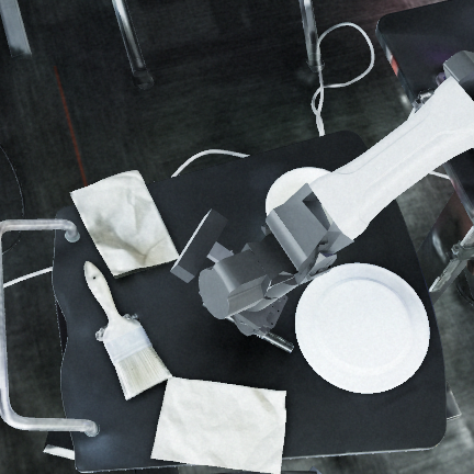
Any idea how far the paint brush near column 132, row 345 is from the white plate near column 352, row 314? 309 millimeters
Does the width of the white plate near column 352, row 314 exceed 100 millimeters? Yes
The white plate near column 352, row 314 is how far from the camera? 973 millimeters
